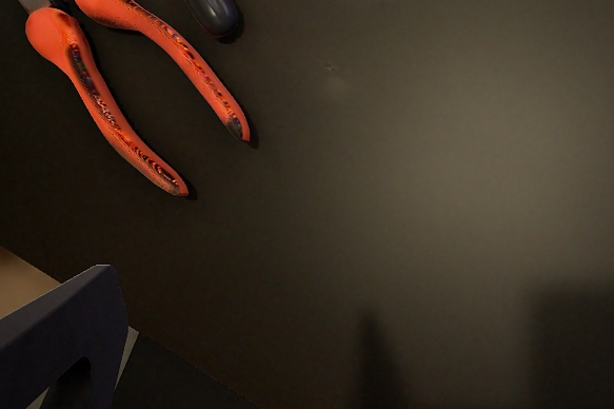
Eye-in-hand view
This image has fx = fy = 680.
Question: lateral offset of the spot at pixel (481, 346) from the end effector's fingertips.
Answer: 39 mm to the right

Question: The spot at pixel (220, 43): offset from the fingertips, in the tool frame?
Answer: 71 mm to the left; 33 mm down; 197 mm forward

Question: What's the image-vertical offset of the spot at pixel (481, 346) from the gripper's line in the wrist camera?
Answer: 119 mm down

